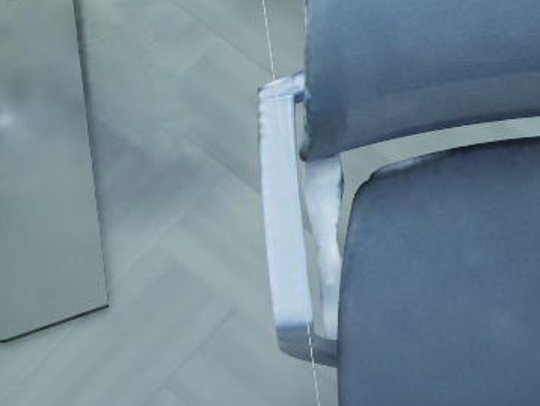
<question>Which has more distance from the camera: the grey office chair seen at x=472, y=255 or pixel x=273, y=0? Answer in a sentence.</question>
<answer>The farther one is pixel x=273, y=0.</answer>
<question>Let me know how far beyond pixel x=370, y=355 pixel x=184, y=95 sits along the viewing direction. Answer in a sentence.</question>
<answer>Depth difference is 69 cm.</answer>
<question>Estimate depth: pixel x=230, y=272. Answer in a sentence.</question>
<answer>Its depth is about 495 cm.</answer>
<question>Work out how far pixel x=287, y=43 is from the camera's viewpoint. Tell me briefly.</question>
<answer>Roughly 510 cm from the viewpoint.</answer>
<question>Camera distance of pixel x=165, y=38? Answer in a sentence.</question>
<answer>I'd say 512 cm.</answer>
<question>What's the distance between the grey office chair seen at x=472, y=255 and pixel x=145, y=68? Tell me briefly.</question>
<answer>Roughly 81 cm in a straight line.</answer>
